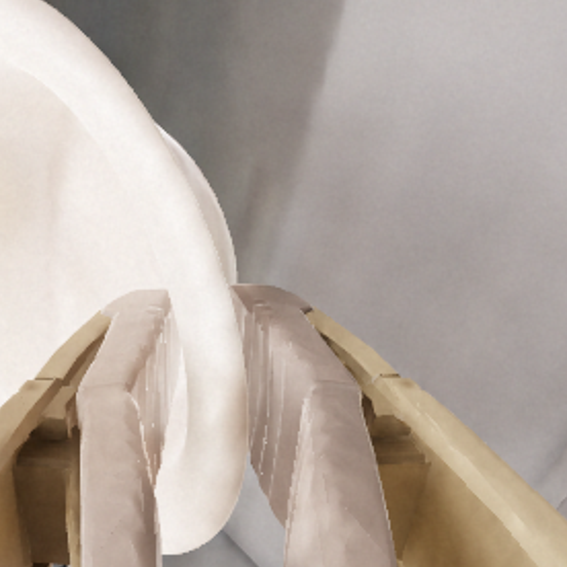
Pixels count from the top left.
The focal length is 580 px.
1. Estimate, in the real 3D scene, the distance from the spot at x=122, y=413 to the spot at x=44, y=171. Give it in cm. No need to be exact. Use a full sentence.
distance from the spot at x=122, y=413 to the spot at x=44, y=171 is roughly 13 centimetres
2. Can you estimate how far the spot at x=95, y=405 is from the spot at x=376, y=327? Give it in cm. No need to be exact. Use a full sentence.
The spot at x=376, y=327 and the spot at x=95, y=405 are 21 centimetres apart.
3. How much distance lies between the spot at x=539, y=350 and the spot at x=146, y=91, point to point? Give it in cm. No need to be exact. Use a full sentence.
From the spot at x=539, y=350 to the spot at x=146, y=91 it is 23 centimetres.
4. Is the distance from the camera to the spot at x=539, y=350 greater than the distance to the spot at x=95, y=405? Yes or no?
Yes
